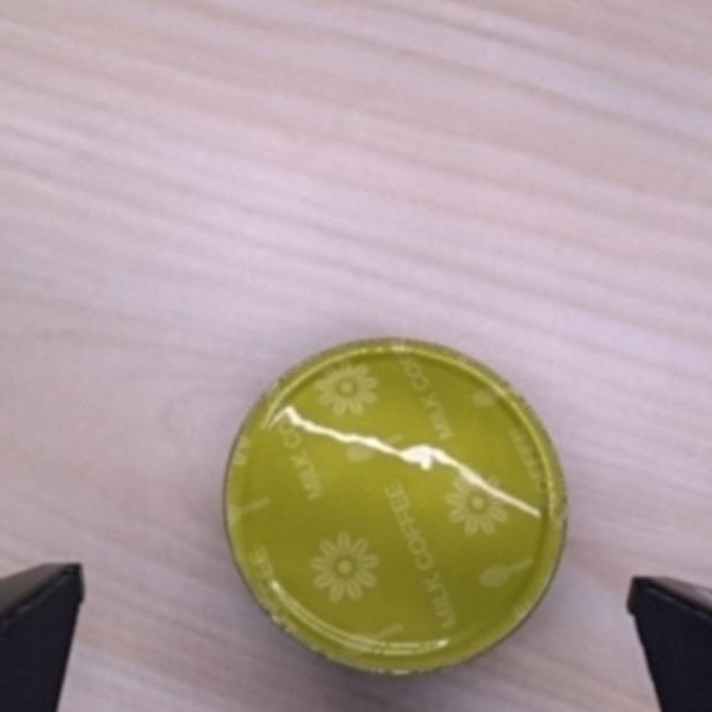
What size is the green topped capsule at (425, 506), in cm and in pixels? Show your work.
Physical size: about 5.3 cm
Endpoints: (222, 506), (567, 506)
Size in pixels = 567 - 222 = 345 px
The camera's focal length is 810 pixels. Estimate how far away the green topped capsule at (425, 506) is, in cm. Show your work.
Distance from the camera = focal length * physical size / size in pixels = 810 * 5.3 / 345 = 12.4 cm
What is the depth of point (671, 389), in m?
0.169
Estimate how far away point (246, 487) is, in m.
0.124
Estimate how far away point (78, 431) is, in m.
0.163
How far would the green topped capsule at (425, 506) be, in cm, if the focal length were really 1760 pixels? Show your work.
Distance from the camera = focal length * physical size / size in pixels = 1760 * 5.3 / 345 = 27.0 cm
